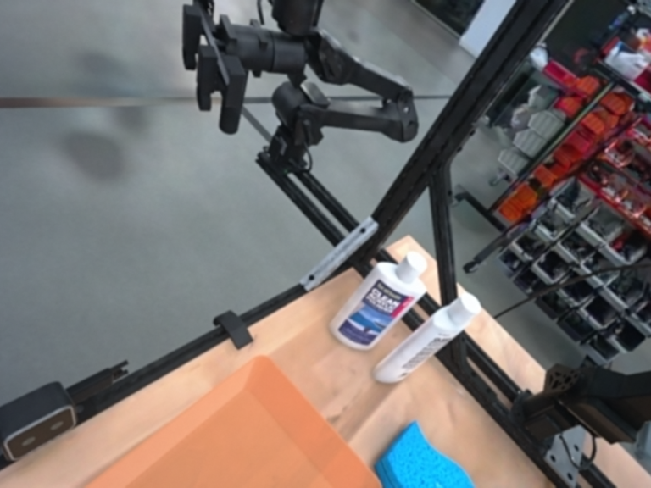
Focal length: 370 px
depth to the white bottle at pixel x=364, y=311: 46 centimetres
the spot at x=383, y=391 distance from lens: 49 centimetres
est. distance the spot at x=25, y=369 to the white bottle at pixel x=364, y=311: 110 centimetres
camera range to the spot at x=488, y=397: 52 centimetres
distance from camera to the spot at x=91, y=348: 119 centimetres
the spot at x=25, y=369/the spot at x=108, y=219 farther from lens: The spot at x=108, y=219
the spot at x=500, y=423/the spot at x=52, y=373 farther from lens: The spot at x=52, y=373
